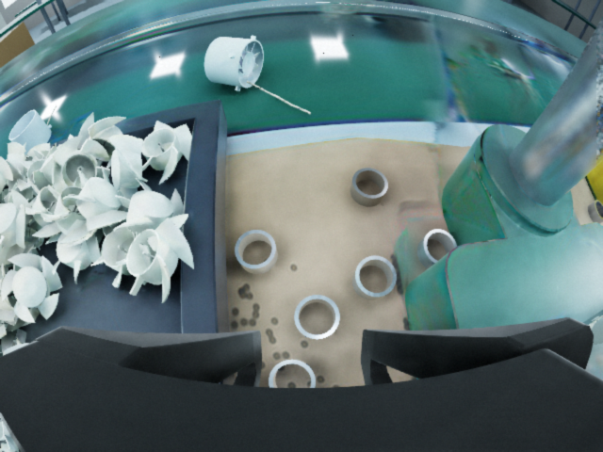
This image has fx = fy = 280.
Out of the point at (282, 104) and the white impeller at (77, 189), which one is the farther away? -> That's the point at (282, 104).
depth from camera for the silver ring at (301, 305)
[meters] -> The depth is 0.142 m.
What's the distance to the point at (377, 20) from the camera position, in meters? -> The point at (377, 20) sits about 0.356 m away.
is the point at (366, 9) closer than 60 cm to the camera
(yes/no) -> yes
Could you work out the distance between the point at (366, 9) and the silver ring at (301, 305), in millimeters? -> Straight line: 480 mm.
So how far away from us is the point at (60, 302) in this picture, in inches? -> About 5.2 in from the camera.
